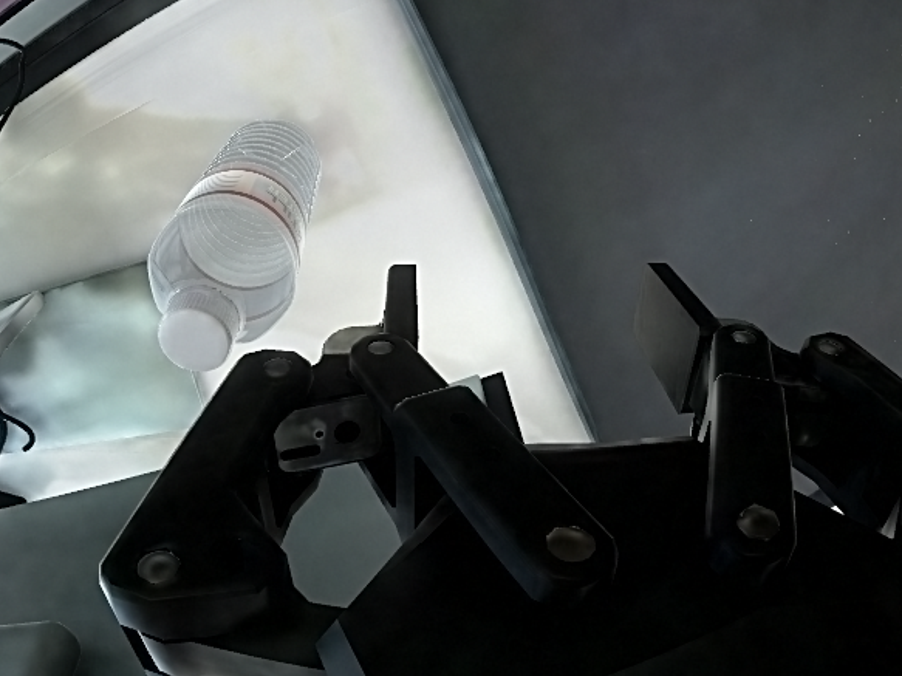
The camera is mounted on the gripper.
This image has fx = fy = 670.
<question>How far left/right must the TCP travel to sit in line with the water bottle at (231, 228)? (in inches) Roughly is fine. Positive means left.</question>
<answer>4</answer>
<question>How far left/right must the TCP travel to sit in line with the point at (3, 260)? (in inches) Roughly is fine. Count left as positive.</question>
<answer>12</answer>
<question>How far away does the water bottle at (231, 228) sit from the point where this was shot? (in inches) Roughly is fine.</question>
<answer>9</answer>
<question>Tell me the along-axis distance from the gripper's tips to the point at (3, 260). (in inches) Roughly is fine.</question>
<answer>9</answer>
